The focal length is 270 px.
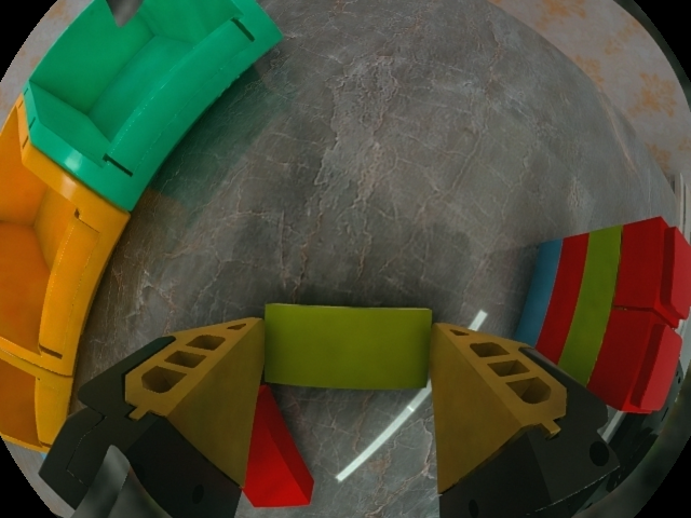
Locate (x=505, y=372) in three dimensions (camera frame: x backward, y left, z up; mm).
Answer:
(-63, -46, -33)

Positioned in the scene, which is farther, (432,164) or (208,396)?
(432,164)

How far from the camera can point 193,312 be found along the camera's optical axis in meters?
0.121

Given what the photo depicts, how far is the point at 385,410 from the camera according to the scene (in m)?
0.115

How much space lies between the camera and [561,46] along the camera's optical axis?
0.509 ft

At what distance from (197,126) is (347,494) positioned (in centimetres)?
23.3

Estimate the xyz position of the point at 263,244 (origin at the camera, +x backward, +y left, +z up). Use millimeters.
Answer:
(-122, 39, 7)

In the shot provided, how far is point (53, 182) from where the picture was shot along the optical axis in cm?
6.4

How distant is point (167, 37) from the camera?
0.443 feet

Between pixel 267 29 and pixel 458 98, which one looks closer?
pixel 267 29

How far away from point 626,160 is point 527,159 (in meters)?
0.130

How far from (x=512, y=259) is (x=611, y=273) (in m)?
0.057

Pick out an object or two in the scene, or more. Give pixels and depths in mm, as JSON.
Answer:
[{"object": "green toy brick", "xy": [581, 363], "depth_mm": 65}, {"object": "blue toy brick", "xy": [543, 288], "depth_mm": 105}, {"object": "small red toy brick", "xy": [621, 350], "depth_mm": 49}, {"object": "green container", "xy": [117, 125], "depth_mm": 130}]

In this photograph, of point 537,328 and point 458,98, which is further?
point 458,98

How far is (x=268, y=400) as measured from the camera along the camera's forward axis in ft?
0.344

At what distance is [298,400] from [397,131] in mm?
144

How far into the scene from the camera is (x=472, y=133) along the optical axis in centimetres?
12.4

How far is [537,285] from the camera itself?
11.1 centimetres
